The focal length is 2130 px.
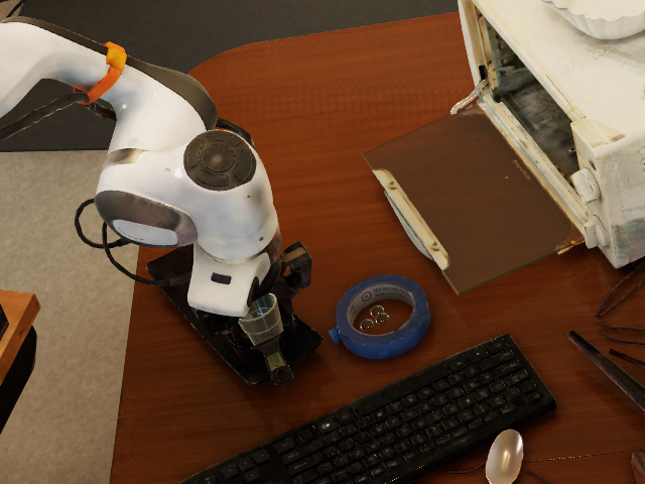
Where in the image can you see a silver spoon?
(502, 469)

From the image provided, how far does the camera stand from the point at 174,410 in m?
2.430

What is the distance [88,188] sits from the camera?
12.768 feet

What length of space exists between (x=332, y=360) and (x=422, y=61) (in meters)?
0.504

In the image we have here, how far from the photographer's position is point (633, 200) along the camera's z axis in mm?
2331

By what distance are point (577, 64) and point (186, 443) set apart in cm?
61.1

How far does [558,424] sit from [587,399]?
4.3 centimetres

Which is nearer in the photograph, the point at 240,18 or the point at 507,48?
the point at 507,48

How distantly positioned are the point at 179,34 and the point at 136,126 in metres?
1.987

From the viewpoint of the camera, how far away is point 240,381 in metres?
2.438

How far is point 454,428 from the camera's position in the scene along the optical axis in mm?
2296

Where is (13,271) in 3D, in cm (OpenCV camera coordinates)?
(-54.9, 5.3, 377.9)

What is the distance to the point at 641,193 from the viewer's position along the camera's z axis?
2.330 m

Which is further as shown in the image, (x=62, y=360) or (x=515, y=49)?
(x=62, y=360)

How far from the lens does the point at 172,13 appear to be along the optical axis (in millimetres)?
4174

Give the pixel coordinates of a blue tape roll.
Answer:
(352, 304)

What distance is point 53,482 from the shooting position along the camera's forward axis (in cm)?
341.6

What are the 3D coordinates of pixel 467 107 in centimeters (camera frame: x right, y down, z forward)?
(17.9, -16.6, 262.5)

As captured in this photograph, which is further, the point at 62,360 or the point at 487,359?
the point at 62,360
